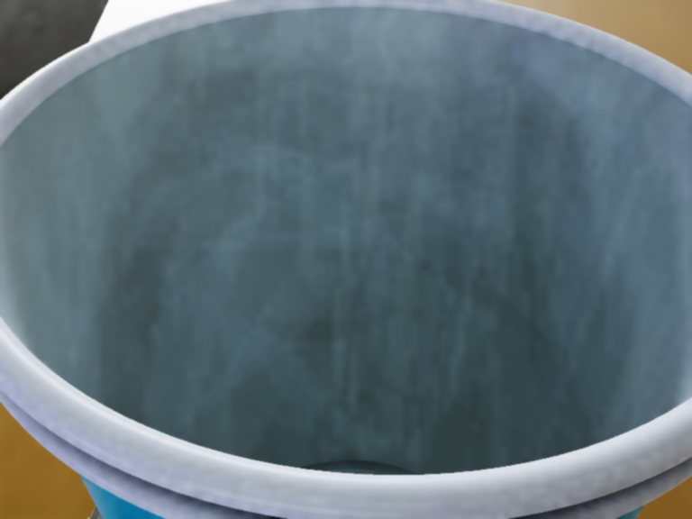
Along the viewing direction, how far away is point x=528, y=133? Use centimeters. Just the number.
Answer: 13.6
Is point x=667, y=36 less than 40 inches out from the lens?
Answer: Yep.
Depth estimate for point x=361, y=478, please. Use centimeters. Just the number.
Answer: 6.2
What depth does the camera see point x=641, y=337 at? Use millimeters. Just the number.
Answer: 123
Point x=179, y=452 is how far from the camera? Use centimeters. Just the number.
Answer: 6.4
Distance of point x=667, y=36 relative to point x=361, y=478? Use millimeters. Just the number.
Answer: 389
